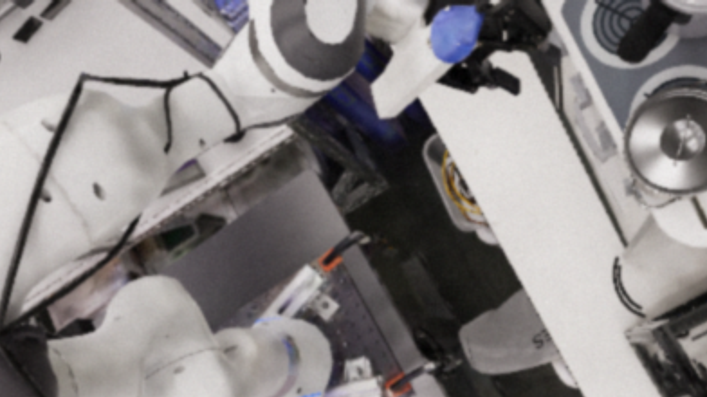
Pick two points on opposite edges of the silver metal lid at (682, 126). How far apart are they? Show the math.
Physical span ≈ 12.1 cm
Endpoints: (682, 86), (682, 196)
Apparent span = 196 - 86 = 110 px
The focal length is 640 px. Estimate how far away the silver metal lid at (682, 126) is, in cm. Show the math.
Distance = focal length * physical span / apparent span = 640 * 12.1 / 110 = 70.4 cm
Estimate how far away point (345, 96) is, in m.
1.819
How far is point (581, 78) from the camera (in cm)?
81.6
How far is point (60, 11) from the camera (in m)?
1.842
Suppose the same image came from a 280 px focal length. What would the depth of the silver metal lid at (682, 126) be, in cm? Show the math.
Distance = focal length * physical span / apparent span = 280 * 12.1 / 110 = 30.8 cm
